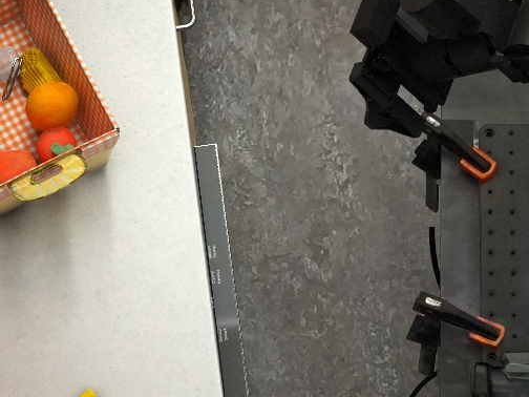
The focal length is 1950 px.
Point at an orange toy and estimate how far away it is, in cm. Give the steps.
Pixel: (56, 106)
Opposite edges: (25, 110), (78, 100)
Apparent size = √((78 - 25)² + (110 - 100)²) = 54 px
True size ≈ 5.9 cm
Distance = focal length · true size / apparent size = 1950 · 5.9 / 54 = 213.1 cm
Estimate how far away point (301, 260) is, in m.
3.065
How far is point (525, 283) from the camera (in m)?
2.231
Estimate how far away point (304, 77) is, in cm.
319.8
